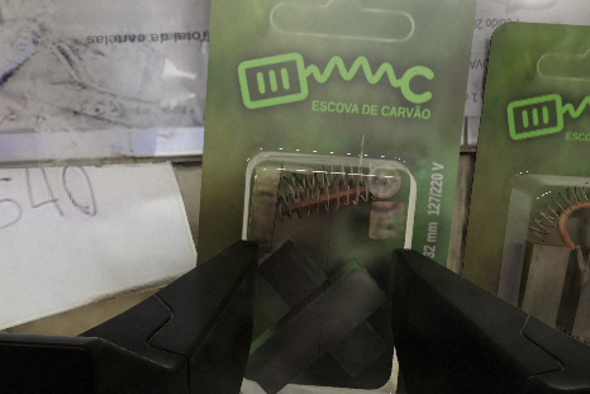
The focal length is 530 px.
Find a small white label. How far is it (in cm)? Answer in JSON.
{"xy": [112, 242], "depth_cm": 14.6}
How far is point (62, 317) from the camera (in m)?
0.151
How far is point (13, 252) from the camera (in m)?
0.147
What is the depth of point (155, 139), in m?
0.141
